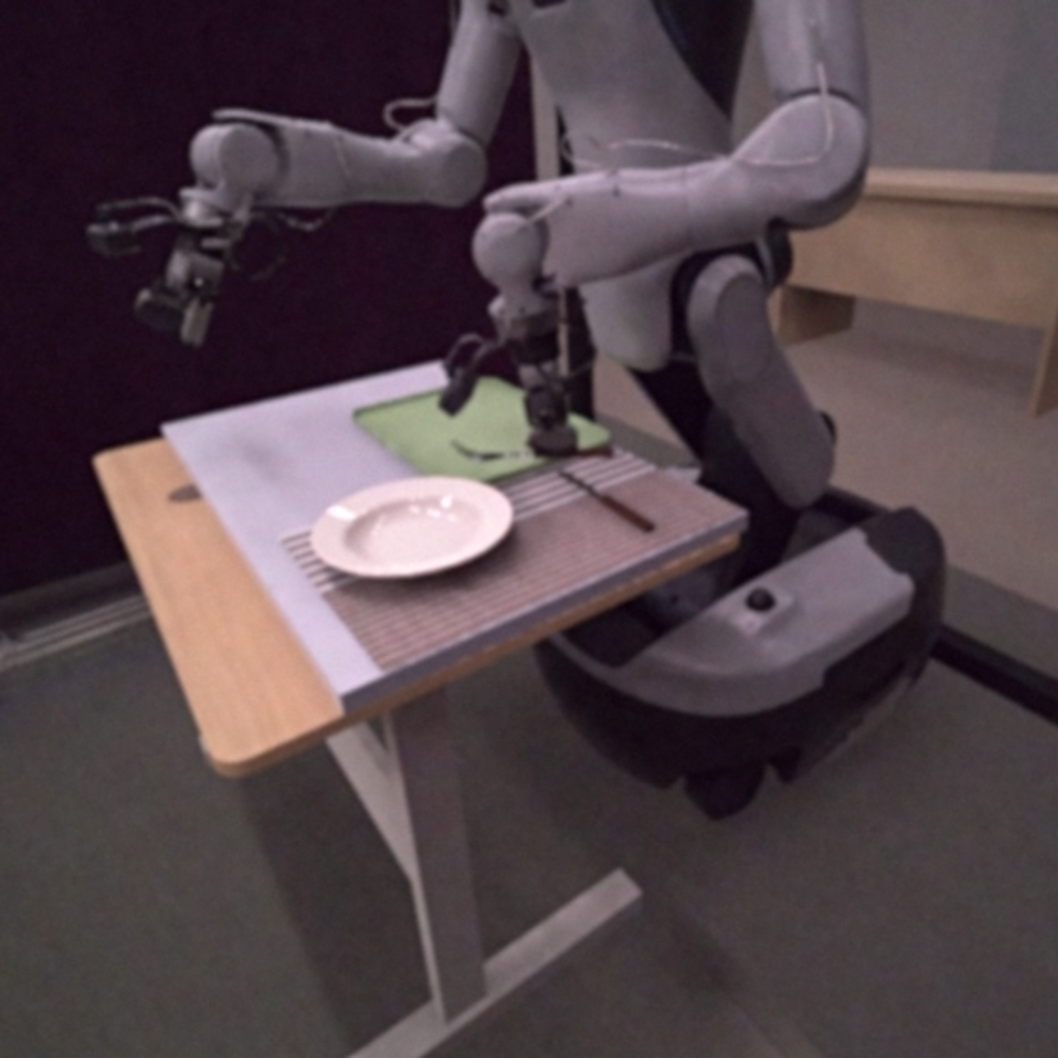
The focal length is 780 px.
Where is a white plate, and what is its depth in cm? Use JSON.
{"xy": [355, 540], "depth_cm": 85.0}
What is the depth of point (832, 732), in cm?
121.3
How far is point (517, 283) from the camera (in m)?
0.81
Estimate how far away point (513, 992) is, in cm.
100.2
